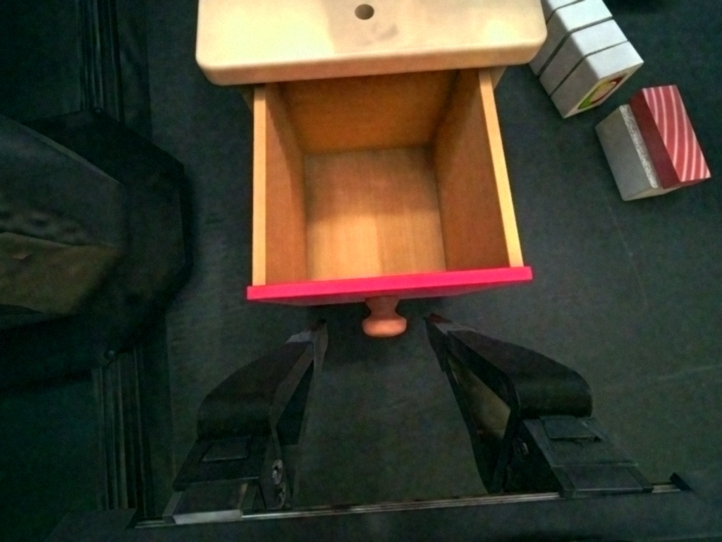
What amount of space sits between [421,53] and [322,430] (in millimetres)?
225

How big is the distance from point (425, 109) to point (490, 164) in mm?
77

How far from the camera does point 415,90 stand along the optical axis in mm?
150

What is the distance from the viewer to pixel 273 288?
0.102 m

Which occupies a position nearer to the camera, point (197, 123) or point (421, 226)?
point (421, 226)

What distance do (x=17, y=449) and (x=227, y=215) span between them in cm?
22.6

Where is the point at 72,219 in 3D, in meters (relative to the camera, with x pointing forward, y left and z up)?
(0.153, 0.171, 0.030)

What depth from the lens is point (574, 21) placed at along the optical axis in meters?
0.194

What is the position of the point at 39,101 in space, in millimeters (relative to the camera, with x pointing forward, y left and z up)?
(238, 298, 156)

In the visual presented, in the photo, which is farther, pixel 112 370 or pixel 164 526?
pixel 112 370

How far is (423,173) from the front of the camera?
0.198 meters

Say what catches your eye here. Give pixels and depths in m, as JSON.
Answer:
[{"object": "toy tuna slice", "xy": [660, 111], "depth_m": 0.184}, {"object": "white sushi slice", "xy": [587, 47], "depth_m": 0.190}, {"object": "white sushi roll block", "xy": [590, 83], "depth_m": 0.192}]

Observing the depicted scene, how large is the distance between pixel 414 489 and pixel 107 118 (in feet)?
1.196

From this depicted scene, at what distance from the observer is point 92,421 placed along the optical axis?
189 millimetres

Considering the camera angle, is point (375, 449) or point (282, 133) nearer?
point (282, 133)

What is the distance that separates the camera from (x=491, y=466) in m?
0.093

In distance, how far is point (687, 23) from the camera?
0.237 m

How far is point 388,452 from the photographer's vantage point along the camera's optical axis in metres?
0.181
